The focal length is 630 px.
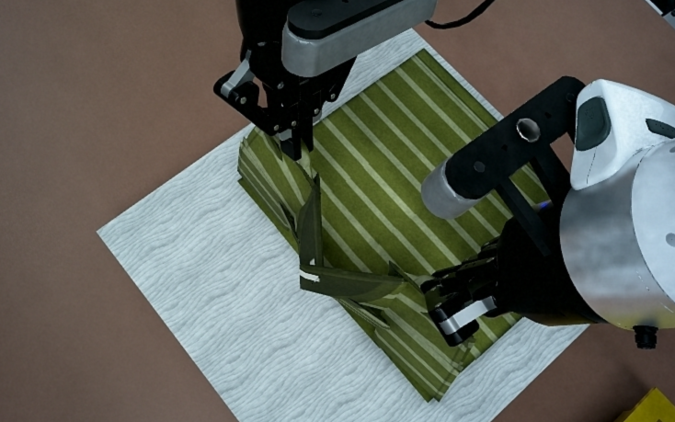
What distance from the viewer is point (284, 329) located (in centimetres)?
62.2

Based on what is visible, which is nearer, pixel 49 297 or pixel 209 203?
pixel 209 203

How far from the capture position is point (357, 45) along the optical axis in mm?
375

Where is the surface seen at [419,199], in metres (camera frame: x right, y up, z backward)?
(0.088, 0.012, -0.672)

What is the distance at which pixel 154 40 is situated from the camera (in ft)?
2.809

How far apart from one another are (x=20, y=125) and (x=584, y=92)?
71.2cm

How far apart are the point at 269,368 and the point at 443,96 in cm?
35.8

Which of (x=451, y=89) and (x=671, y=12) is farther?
(x=671, y=12)

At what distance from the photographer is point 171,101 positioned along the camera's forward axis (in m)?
0.824

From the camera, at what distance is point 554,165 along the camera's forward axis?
34.2 cm

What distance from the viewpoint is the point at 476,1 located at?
904 millimetres

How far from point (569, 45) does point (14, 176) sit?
0.761 metres

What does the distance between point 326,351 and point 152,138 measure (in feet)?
1.231

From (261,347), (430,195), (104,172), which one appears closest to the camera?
(430,195)

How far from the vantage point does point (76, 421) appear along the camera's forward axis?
2.234 ft

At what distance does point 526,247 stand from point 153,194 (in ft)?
1.440

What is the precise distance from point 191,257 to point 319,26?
36.2cm

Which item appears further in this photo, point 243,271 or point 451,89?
point 451,89

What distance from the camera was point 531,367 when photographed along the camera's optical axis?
0.618m

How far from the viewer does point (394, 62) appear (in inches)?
28.99

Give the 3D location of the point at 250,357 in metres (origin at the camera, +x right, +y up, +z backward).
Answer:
(-0.085, -0.143, -0.611)

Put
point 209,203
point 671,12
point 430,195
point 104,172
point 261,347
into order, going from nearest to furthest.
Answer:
1. point 430,195
2. point 261,347
3. point 209,203
4. point 104,172
5. point 671,12

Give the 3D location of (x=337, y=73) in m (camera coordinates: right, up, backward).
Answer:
(0.000, 0.112, -0.507)
